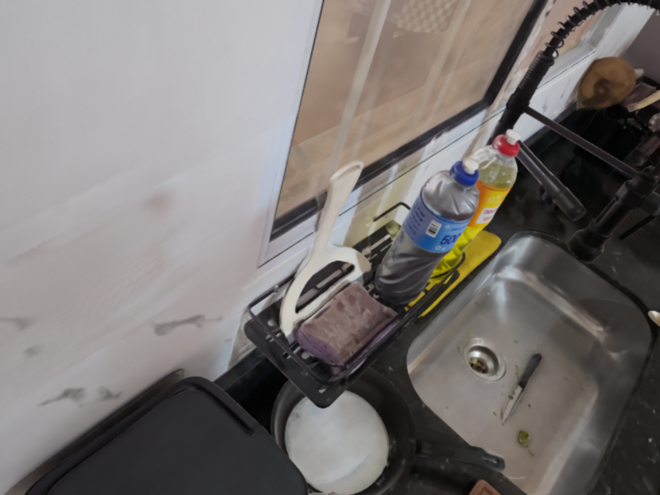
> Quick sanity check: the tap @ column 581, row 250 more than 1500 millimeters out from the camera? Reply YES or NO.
NO
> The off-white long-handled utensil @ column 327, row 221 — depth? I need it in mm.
about 588 millimeters
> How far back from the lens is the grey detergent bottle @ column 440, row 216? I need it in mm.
about 561 millimeters
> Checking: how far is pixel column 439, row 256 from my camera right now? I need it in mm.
about 611 millimeters
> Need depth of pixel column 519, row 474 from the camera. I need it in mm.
about 943 millimeters
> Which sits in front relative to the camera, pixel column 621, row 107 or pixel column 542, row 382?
pixel column 542, row 382
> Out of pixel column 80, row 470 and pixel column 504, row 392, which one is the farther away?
pixel column 504, row 392
